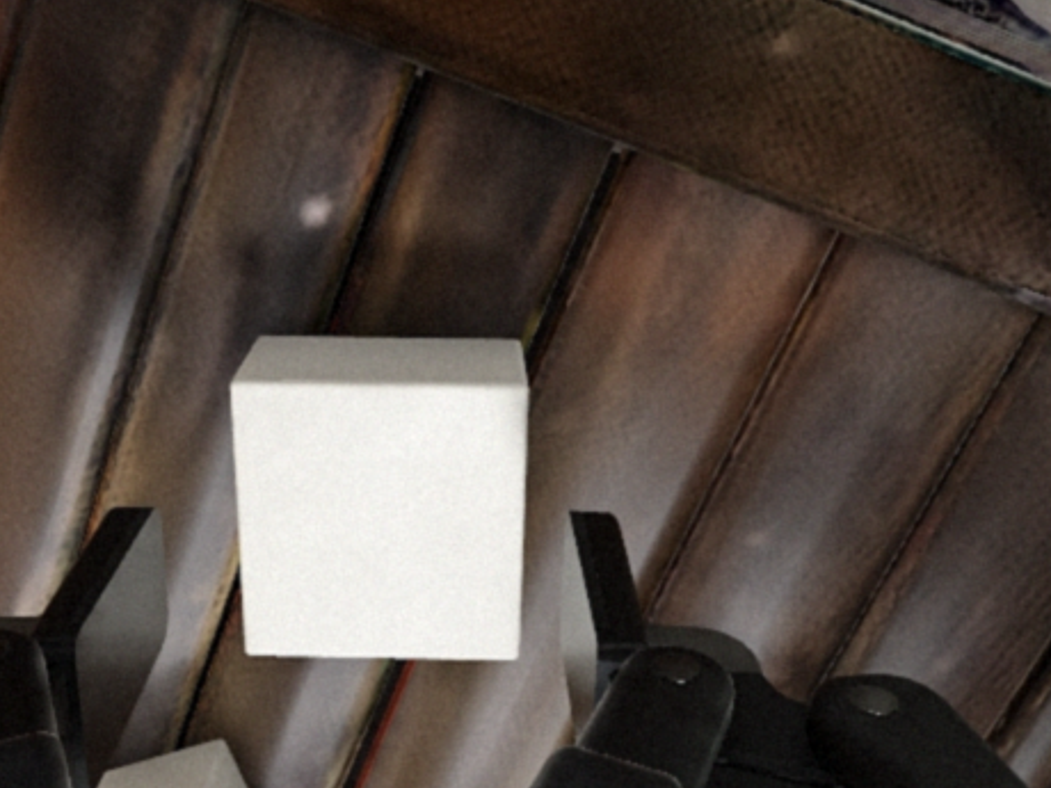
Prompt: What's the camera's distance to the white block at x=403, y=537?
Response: Its depth is about 18.0 centimeters.

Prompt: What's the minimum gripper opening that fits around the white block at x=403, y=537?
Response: 4.6 centimeters wide.

